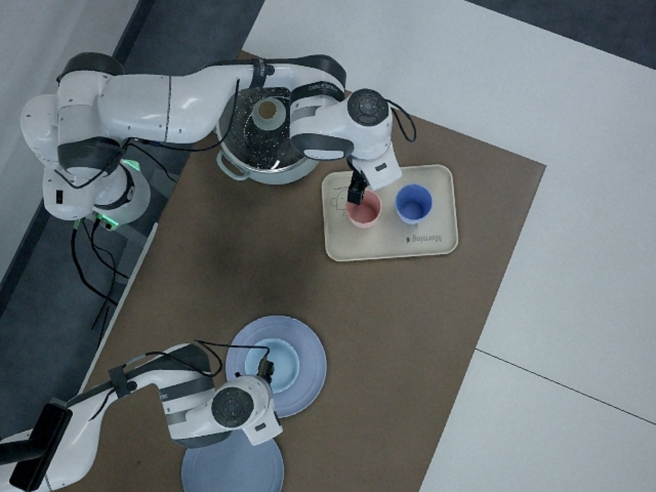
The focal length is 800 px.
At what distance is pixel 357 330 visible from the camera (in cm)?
180.9

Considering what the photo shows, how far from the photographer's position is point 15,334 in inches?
103.24

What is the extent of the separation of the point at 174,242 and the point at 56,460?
0.67 metres

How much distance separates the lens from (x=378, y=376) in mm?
1789

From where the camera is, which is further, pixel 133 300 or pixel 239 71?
pixel 133 300

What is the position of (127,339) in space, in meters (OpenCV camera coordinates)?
(-0.462, 0.216, 1.837)

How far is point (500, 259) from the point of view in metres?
1.82

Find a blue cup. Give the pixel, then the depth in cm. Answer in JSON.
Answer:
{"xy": [413, 195], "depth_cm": 181.3}

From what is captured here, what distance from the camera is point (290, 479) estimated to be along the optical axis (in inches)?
69.37

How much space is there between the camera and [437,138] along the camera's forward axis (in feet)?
6.15

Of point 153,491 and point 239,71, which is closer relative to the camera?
point 239,71

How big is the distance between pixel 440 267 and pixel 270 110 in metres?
0.52

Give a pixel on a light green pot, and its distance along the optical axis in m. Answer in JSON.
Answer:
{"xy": [300, 170], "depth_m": 1.793}

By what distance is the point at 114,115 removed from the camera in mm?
1284

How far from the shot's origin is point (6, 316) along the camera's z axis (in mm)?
2635

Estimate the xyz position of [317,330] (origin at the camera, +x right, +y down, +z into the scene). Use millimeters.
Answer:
(-25, 193, 1815)

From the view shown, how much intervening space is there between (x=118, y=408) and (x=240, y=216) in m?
0.52

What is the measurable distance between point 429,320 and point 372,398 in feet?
0.71

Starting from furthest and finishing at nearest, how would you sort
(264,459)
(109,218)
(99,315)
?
1. (99,315)
2. (109,218)
3. (264,459)
